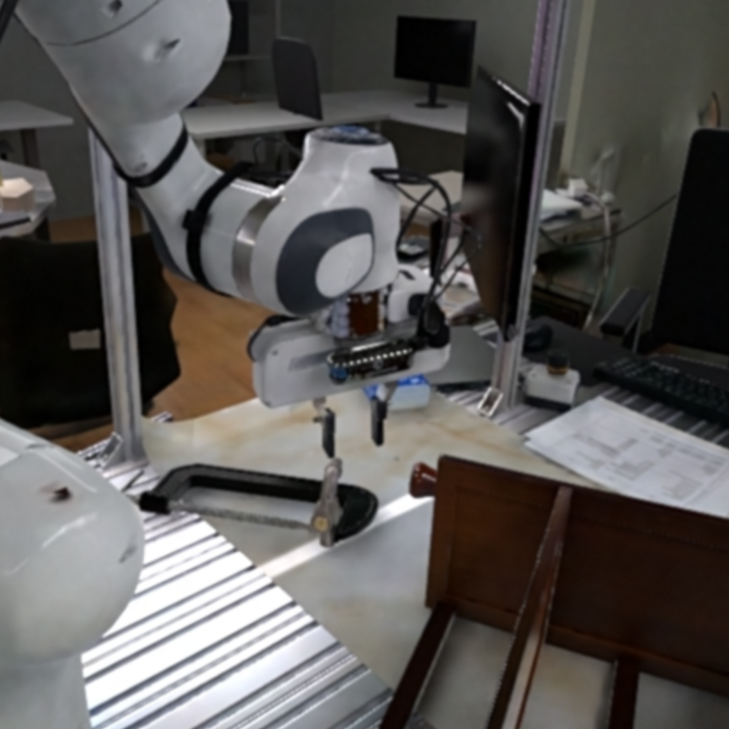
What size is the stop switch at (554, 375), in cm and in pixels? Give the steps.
Physical span ~ 10.2 cm
Edges: (547, 409), (560, 349)
Span in pixels = sqrt((560 - 547)**2 + (409 - 349)**2) = 61 px
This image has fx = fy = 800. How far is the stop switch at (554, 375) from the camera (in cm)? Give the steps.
Depth = focal length * physical span / span in pixels = 800 * 10.2 / 61 = 133.8 cm
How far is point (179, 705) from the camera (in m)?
0.784
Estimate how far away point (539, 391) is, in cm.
132.7
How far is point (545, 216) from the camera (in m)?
2.270
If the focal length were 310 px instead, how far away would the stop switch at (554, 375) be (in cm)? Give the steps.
Depth = focal length * physical span / span in pixels = 310 * 10.2 / 61 = 51.8 cm
